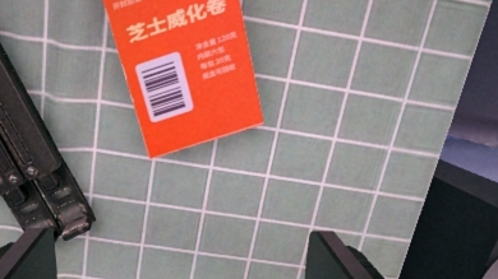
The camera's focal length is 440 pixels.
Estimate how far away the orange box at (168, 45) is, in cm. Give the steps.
Real span ≈ 8.2 cm
Edge pixels: (120, 60), (243, 24)
Span in the image = √((243 − 120)² + (60 − 24)²) = 128 px
Distance = focal length × real span / span in the image = 440 × 8.2 / 128 = 28.2 cm
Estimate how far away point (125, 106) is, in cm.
33.9
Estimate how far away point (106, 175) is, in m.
0.357
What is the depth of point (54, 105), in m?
0.337
